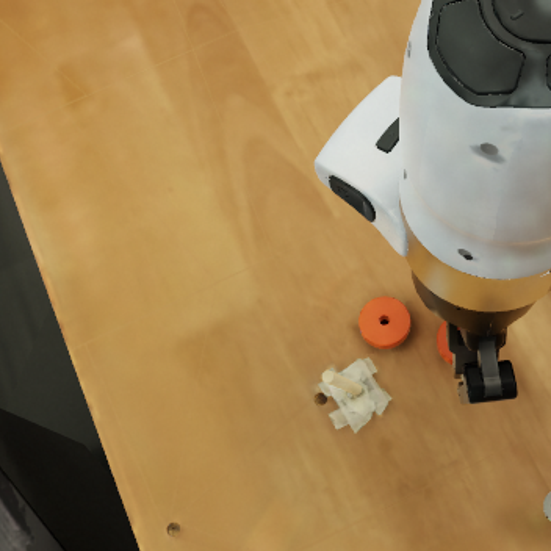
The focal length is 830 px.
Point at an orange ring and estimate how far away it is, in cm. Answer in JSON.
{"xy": [381, 338], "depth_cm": 59.0}
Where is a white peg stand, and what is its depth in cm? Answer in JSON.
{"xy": [351, 398], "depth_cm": 58.3}
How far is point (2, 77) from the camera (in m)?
0.703
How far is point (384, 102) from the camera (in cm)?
40.9
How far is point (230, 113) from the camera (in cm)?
67.5
